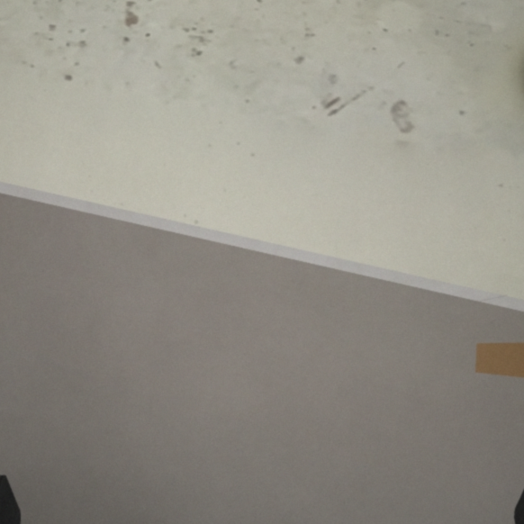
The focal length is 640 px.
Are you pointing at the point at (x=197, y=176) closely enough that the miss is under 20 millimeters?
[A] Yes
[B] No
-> [B] No
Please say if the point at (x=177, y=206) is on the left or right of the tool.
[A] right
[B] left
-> [B] left
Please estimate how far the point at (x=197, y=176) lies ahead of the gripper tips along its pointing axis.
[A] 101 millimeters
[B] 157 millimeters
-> [B] 157 millimeters
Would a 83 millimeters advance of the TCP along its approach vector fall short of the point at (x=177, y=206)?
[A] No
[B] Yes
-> [B] Yes
